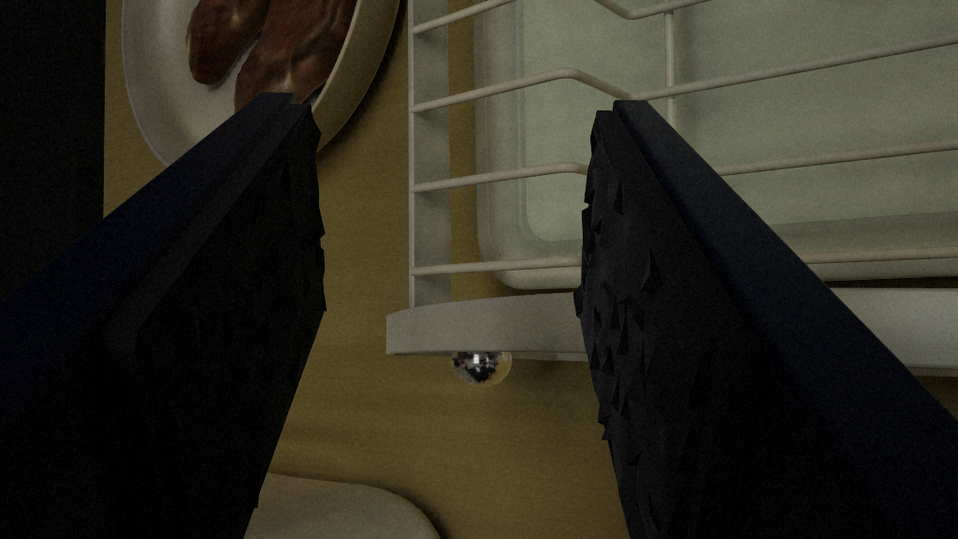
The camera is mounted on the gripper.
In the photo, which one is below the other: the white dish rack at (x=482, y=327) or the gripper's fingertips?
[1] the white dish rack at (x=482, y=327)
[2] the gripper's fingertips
1
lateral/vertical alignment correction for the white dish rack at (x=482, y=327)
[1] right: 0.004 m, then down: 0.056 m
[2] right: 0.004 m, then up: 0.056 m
1
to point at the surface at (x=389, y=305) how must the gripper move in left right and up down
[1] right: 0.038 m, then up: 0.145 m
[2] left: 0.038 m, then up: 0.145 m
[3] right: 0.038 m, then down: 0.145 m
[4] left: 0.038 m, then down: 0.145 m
4
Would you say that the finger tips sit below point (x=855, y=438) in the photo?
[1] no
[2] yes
1
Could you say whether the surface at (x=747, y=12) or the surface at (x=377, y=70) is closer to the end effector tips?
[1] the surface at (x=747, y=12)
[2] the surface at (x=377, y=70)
1
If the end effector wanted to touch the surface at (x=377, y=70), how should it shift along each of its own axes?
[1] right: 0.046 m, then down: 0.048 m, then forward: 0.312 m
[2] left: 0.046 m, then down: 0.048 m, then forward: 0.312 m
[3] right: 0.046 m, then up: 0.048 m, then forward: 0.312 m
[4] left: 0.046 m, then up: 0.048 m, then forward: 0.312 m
2
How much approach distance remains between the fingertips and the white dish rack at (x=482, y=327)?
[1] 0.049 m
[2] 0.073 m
2
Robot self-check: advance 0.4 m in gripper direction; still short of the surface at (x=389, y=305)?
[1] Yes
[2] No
2
